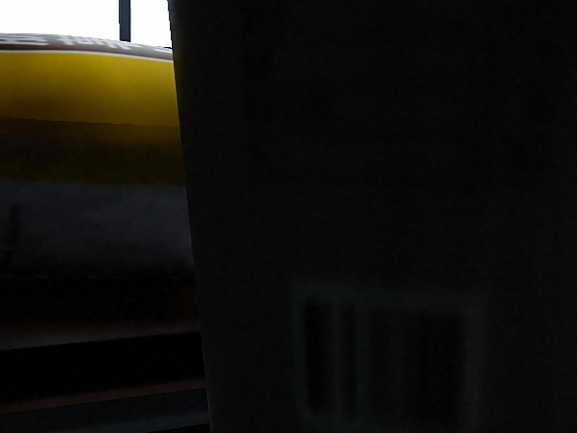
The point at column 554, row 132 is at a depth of 11 cm.
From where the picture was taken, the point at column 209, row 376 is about 15 cm away.
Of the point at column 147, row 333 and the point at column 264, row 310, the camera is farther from the point at column 147, row 333.
